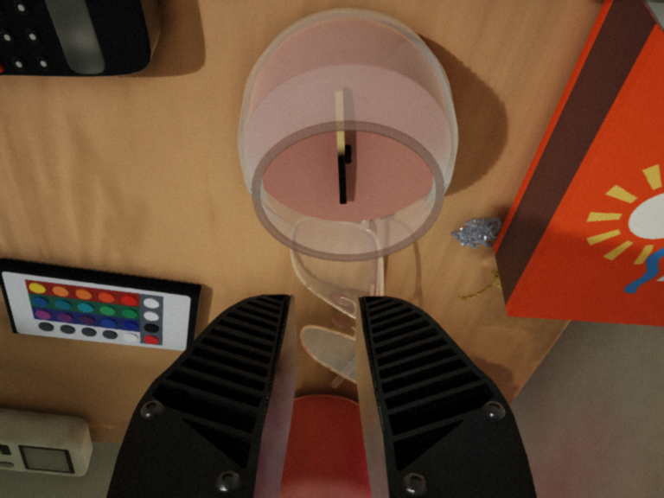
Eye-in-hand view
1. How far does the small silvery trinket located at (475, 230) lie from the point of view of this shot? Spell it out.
two hundred sixty-eight millimetres
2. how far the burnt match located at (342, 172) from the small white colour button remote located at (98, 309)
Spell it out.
one hundred seventy-one millimetres
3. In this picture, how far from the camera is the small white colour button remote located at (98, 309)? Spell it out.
three hundred eight millimetres
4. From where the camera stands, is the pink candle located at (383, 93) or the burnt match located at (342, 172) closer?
the pink candle
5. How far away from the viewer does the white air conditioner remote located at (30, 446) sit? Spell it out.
four hundred one millimetres
